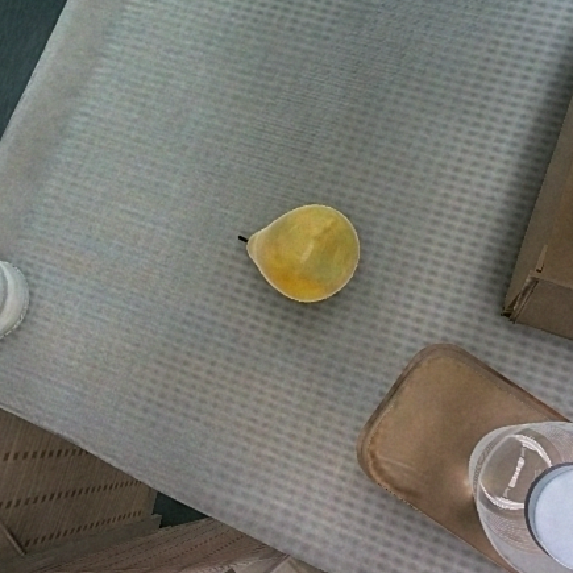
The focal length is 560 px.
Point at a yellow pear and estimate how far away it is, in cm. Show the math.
Position in the image: (303, 237)
Endpoints: (263, 276), (355, 231)
Size in the image = sqrt((355 - 263)**2 + (276 - 231)**2) = 102 px
Physical size ~ 7.6 cm
Depth = focal length * physical size / size in the image = 560 * 7.6 / 102 = 41.7 cm
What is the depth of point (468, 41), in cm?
46.1
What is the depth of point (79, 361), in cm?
48.2
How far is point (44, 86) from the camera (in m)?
0.527
